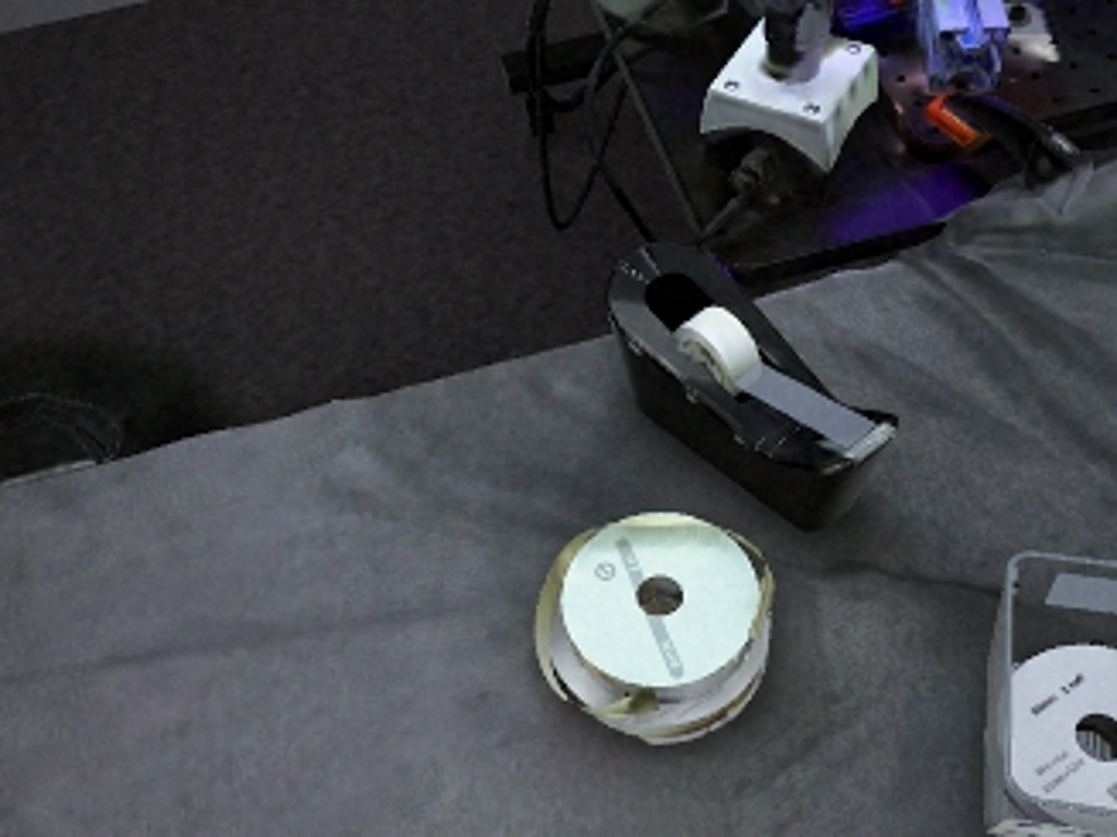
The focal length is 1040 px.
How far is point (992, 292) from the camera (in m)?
0.567
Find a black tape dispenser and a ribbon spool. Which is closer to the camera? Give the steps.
Black tape dispenser: pixel (787, 428), depth ≈ 47.6 cm
Ribbon spool: pixel (705, 630), depth ≈ 43.0 cm
Compare the depths: 43.0 < 47.6
Closer: ribbon spool
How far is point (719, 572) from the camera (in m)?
0.443
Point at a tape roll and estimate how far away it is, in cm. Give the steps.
Location: (722, 350)
Endpoints: (692, 318), (745, 371)
Apparent size = √((745 - 692)² + (371 - 318)²) = 75 px
Actual size ≈ 3.5 cm
Distance = focal length · actual size / apparent size = 1040 · 3.5 / 75 = 48.5 cm
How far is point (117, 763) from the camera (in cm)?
46.0
